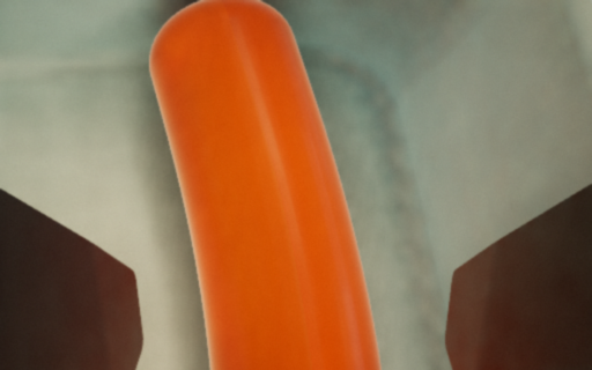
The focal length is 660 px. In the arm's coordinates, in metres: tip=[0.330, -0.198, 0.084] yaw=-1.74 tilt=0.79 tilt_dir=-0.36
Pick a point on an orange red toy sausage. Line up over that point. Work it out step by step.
Orange red toy sausage: pixel (274, 175)
Spot straight below the gripper: (281, 314)
Offset right in the picture: about -0.002 m
Offset up in the picture: about 0.021 m
Picture right, in the arm's axes = (cos(yaw), sin(yaw)) = (cos(-1.74), sin(-1.74)) = (-0.168, -0.986)
Picture up, in the arm's axes = (-sin(yaw), cos(yaw)) = (0.986, -0.168)
Move = offset right * picture right + offset up * picture up = -0.002 * (-0.168, -0.986) + 0.021 * (0.986, -0.168) = (0.021, -0.002) m
New position = tip + move = (0.330, -0.198) + (0.021, -0.002) = (0.351, -0.200) m
Length of the move = sqrt(0.021^2 + (-0.002)^2) = 0.021 m
Lined up to begin with (within 0.02 m)? 0.021 >= 0.02, so no
